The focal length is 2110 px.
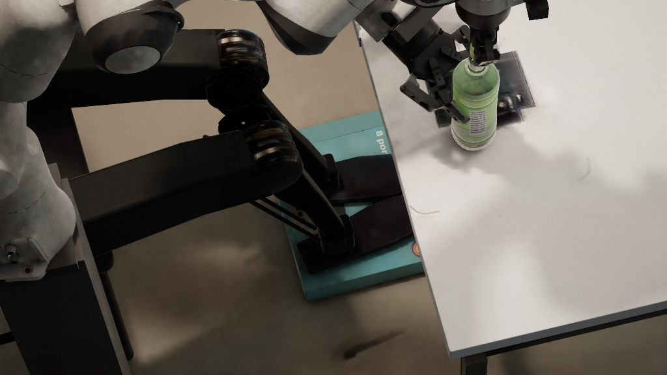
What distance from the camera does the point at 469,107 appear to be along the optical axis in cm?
300.4

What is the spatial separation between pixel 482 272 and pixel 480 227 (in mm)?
72

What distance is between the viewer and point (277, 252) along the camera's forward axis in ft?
12.82

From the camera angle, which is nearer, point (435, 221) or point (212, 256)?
point (435, 221)

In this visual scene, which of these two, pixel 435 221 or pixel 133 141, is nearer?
pixel 435 221

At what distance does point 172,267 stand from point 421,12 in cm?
109.7

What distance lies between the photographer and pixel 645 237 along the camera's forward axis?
305.4 centimetres

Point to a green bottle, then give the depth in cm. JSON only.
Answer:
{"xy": [473, 82], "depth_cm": 296.4}

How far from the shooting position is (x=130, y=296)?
3.88 m

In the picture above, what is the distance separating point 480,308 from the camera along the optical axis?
118.64 inches

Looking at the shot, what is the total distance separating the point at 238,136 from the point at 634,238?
2.289 feet

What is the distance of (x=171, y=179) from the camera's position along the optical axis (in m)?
3.36

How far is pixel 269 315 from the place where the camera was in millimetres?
3849

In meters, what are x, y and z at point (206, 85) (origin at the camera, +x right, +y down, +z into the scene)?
(-0.209, -0.168, 3.491)

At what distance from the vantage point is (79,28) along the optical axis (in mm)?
2608

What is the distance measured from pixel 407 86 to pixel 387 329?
2.980ft

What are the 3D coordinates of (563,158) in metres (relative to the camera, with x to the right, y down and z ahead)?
(0.339, -0.043, 3.119)

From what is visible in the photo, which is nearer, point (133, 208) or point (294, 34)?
point (294, 34)
